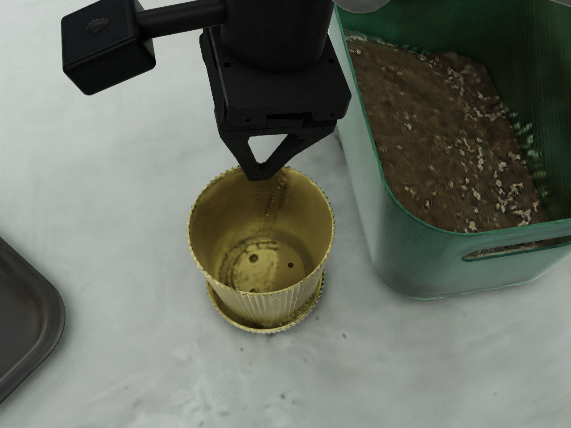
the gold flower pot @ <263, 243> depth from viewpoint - 48.5 cm.
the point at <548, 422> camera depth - 42.9 cm.
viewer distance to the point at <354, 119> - 42.0 cm.
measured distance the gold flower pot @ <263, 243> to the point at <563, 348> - 24.0 cm.
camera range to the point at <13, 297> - 47.5 cm.
